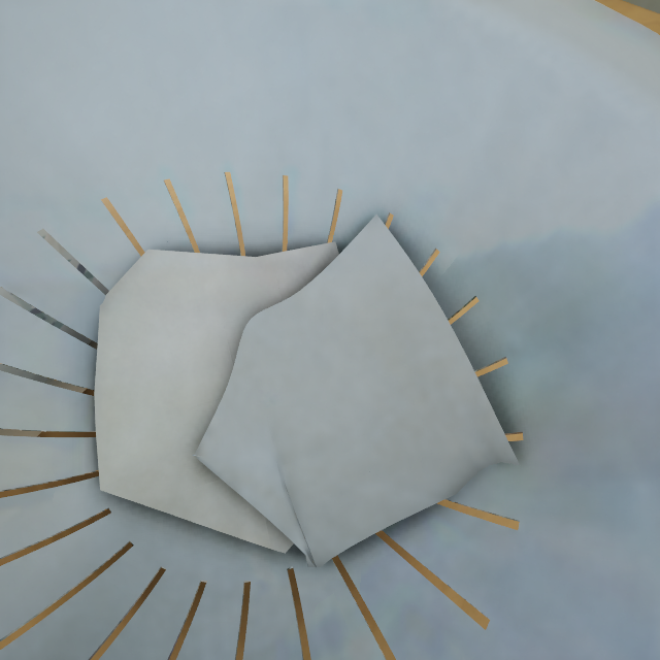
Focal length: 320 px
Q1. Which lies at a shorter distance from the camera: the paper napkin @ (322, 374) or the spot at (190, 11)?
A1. spot at (190, 11)

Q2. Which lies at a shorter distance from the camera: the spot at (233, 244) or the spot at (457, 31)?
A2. spot at (457, 31)

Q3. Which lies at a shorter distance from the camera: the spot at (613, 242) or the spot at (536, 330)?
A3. spot at (613, 242)

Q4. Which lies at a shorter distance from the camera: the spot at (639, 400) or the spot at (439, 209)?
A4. spot at (639, 400)

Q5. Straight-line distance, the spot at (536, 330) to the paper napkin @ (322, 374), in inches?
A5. 3.5

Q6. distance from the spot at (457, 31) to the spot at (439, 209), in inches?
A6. 2.1

